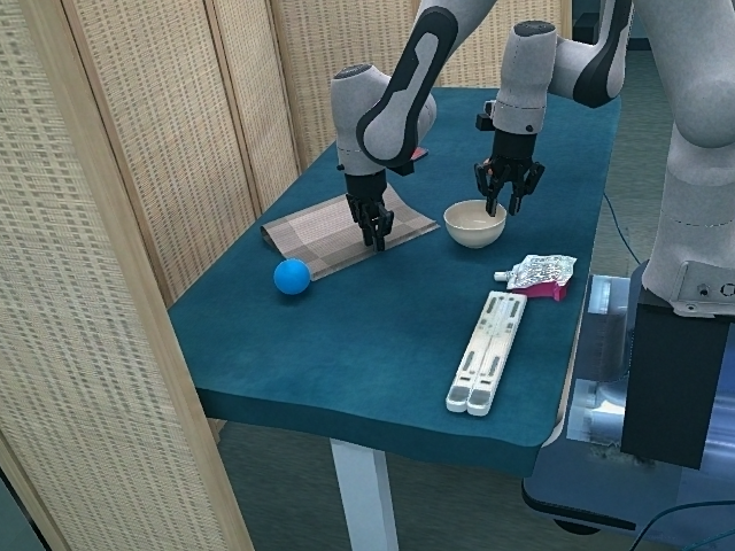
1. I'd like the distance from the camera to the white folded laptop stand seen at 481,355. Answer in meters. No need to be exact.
1.0 m.
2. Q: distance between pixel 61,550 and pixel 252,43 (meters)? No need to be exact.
1.4 m.
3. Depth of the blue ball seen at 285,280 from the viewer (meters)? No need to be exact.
1.2 m.
